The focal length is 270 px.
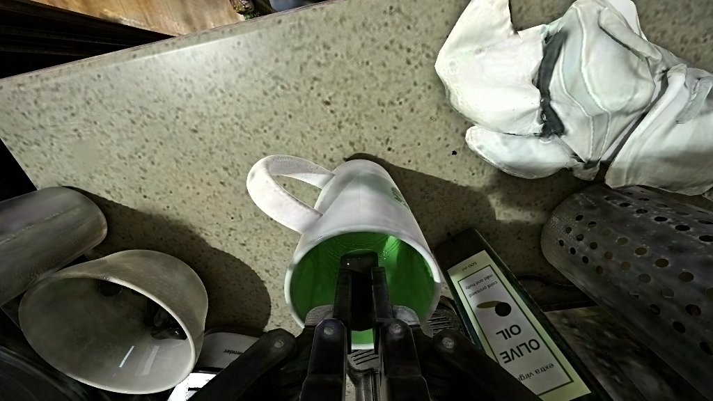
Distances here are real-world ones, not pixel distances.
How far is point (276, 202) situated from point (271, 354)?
0.07 meters

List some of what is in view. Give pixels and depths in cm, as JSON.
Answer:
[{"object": "white bowl", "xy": [95, 322], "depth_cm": 30.3}, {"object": "white cloth", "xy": [604, 61], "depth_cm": 19.8}, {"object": "metal utensil holder", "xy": [687, 229], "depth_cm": 26.3}]

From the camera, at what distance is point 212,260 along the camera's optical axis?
0.32m

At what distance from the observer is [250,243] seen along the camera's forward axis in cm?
30.9

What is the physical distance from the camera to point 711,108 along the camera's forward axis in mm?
217

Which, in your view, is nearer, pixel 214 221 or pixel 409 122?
pixel 409 122

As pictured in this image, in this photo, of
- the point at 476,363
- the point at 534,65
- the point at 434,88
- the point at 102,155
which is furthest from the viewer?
the point at 102,155

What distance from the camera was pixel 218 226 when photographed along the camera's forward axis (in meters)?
0.30

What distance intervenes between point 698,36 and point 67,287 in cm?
61.7

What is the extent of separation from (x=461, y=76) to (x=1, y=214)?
15.27 inches

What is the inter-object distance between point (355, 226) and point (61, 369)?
0.36m

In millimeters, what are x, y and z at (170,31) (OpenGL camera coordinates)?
(-653, 595, -959)

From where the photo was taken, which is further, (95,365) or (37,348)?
(95,365)

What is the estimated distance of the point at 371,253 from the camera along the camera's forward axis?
147 mm

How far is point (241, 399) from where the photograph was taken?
0.08m

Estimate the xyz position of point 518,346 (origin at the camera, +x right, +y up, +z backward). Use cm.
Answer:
(10.8, -9.7, -18.1)

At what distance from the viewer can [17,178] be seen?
28.5 centimetres

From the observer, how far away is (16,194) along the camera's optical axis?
0.28m
